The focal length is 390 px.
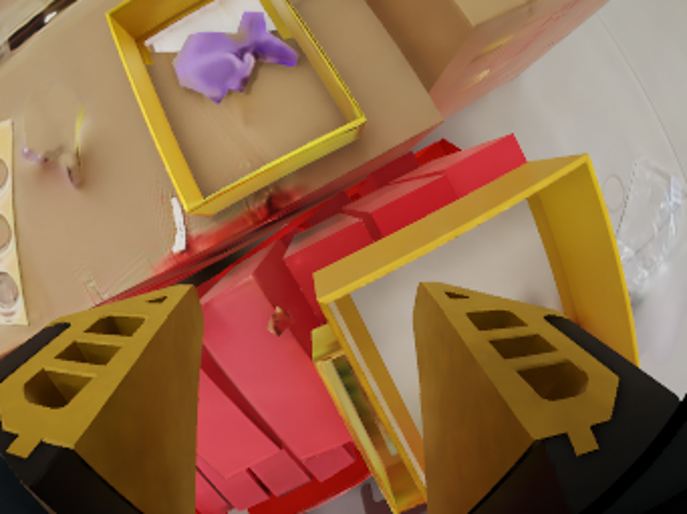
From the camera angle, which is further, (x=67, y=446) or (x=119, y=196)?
(x=119, y=196)

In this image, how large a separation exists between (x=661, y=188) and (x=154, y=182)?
86.8 cm

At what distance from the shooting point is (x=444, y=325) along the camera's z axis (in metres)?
0.08

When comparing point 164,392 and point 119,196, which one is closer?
point 164,392

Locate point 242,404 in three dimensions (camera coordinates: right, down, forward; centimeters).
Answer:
(-6.9, 10.4, 25.7)

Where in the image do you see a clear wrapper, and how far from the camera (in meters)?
[651, 230], 0.613 meters

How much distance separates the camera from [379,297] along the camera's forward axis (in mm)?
184

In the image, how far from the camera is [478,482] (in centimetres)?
5.4

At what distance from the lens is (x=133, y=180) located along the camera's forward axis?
266 mm

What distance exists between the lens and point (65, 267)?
10.71 inches

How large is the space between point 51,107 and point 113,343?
0.32 m

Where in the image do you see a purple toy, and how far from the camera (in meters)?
(224, 51), 0.246 meters

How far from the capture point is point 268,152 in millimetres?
268

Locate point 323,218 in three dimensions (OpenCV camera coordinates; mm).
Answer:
(-21, -40, 414)

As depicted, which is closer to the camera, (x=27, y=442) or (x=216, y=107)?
(x=27, y=442)

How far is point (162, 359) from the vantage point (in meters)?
0.07

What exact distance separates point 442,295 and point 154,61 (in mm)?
295

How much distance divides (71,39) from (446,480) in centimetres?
40.0

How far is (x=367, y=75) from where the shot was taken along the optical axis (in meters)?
0.27
